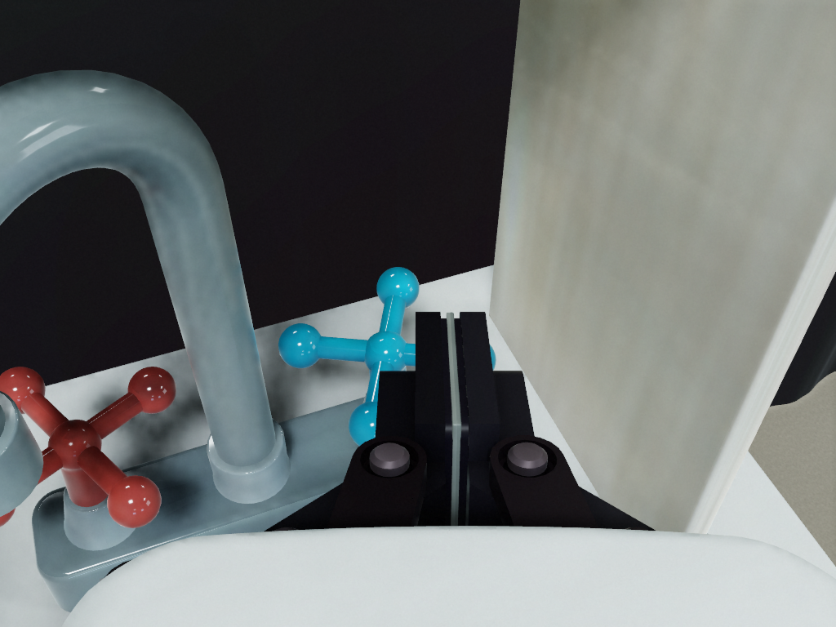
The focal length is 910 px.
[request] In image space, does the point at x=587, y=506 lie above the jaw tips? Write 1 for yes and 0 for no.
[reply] 0
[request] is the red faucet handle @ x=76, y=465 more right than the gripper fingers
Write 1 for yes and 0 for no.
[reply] 0
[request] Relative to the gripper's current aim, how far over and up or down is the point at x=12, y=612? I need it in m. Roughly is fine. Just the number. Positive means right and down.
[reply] [-0.12, +0.10]
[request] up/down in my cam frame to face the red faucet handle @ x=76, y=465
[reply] down
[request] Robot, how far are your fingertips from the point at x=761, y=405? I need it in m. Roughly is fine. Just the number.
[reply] 0.07
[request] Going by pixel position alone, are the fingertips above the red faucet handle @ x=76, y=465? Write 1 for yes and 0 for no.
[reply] 1
